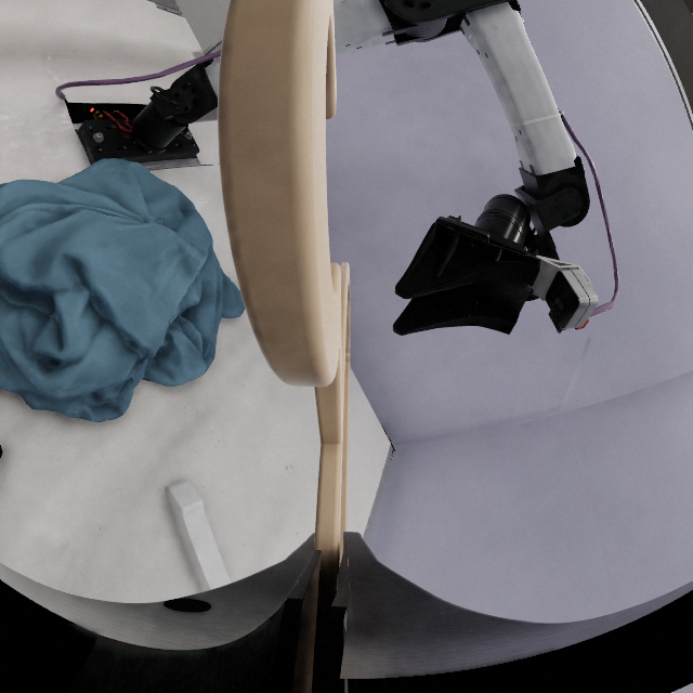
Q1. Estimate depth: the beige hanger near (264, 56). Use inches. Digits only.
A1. 0.7

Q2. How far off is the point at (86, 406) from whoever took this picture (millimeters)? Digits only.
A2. 217

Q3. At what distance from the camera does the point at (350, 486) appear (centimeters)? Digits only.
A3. 58.7

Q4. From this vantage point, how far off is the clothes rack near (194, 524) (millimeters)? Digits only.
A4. 279

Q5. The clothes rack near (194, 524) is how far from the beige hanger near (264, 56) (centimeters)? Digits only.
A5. 35.9

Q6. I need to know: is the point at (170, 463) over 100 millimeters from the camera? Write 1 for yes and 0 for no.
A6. 1

